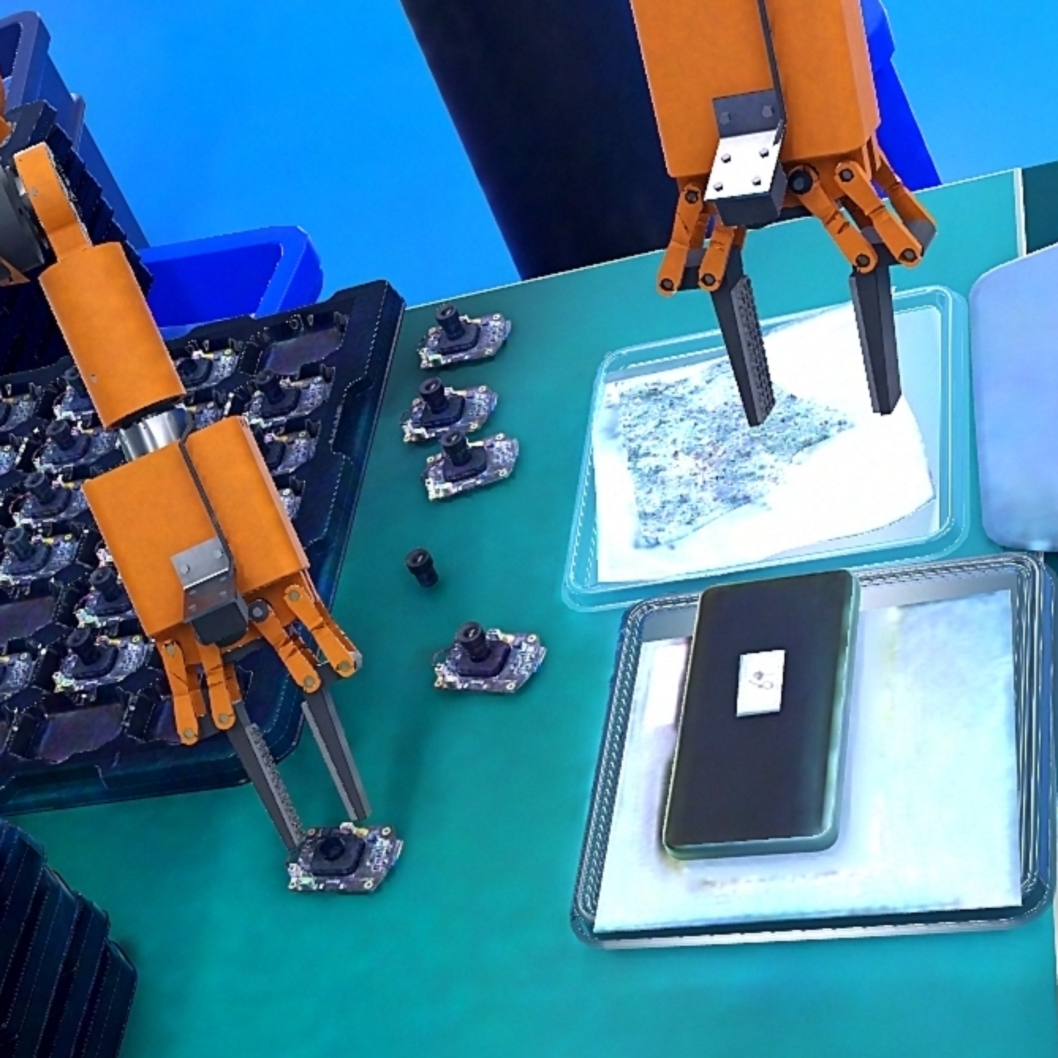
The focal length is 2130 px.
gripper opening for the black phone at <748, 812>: 3 inches
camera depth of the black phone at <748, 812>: 38 inches
